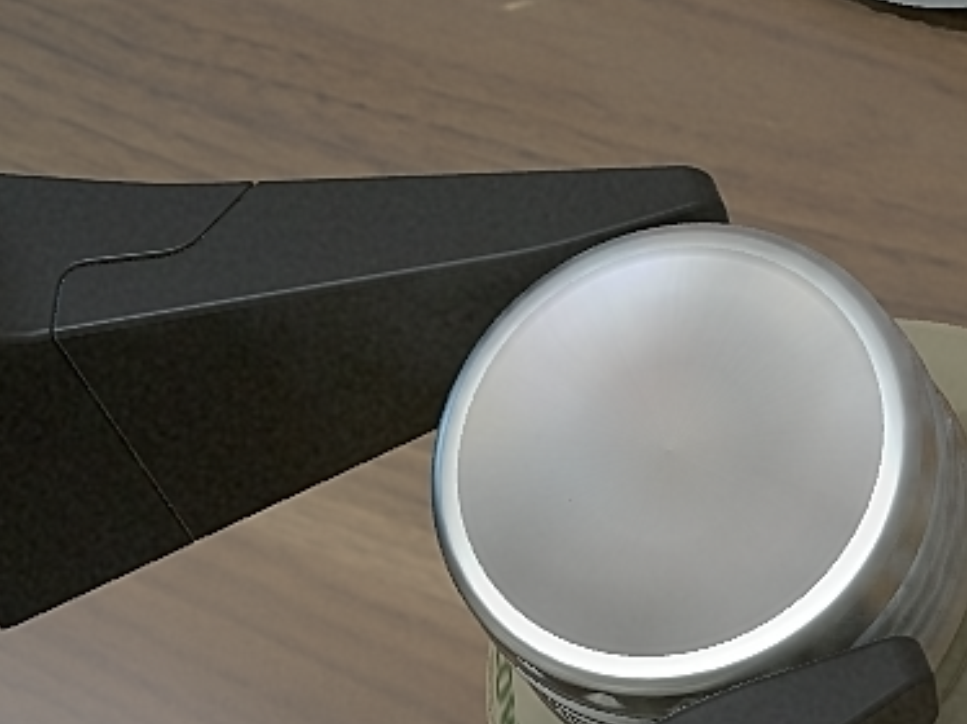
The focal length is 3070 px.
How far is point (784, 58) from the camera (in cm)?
52.5
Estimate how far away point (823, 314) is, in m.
0.22
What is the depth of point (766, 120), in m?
0.52
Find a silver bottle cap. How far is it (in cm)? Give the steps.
Location: (691, 422)
Opposite edges: (437, 531), (953, 410)
Apparent span = √((953 - 437)² + (531 - 410)²) = 530 px
Physical span ≈ 3.9 cm
Depth = focal length · physical span / apparent span = 3070 · 3.9 / 530 = 22.6 cm
